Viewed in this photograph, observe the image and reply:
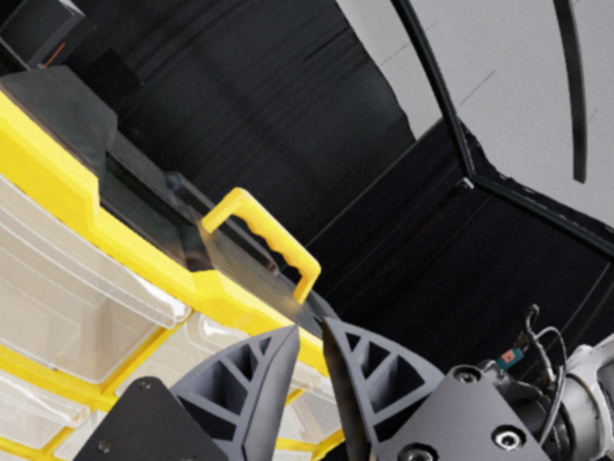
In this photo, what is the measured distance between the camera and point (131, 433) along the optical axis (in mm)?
43

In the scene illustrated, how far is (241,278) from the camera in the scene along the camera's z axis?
0.574 ft

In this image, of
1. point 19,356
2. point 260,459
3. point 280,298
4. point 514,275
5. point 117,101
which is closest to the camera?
point 260,459

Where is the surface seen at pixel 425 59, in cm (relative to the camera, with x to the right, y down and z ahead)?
(47.3, -67.7, 115.8)

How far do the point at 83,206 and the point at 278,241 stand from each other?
148 mm

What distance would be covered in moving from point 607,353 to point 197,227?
1.013 feet

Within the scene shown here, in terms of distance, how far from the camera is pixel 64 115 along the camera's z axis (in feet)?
0.38

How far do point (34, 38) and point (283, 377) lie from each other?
1.48 meters

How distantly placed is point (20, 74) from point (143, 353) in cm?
14.1

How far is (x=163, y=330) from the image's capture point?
14.2cm

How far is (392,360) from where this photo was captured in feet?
0.26

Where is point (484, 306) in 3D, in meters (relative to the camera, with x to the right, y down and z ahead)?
(0.993, 0.420, 1.660)

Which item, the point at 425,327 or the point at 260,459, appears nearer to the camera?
the point at 260,459

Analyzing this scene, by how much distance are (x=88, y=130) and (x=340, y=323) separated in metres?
0.14

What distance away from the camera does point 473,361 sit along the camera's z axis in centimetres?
148.9

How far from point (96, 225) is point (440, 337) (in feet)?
6.27

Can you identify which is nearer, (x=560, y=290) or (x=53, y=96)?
(x=53, y=96)

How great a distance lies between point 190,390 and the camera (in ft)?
0.22

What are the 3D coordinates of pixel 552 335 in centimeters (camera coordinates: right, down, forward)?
(122.4, 51.8, 130.7)

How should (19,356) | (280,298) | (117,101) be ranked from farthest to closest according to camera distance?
(117,101) → (280,298) → (19,356)

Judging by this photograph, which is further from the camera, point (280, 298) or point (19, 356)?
point (280, 298)

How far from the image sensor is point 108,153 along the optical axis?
0.457 feet

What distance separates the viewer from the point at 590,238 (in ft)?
3.41
